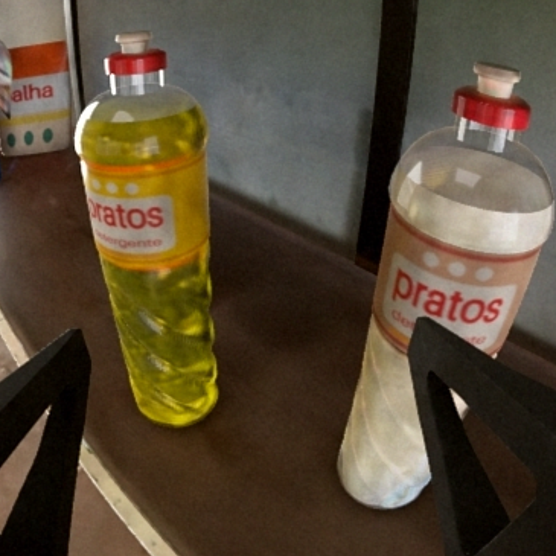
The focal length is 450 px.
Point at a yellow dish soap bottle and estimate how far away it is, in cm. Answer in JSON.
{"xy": [162, 139], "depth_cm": 18.3}
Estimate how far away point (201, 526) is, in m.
0.22
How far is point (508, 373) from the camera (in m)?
0.08
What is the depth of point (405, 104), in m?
0.35
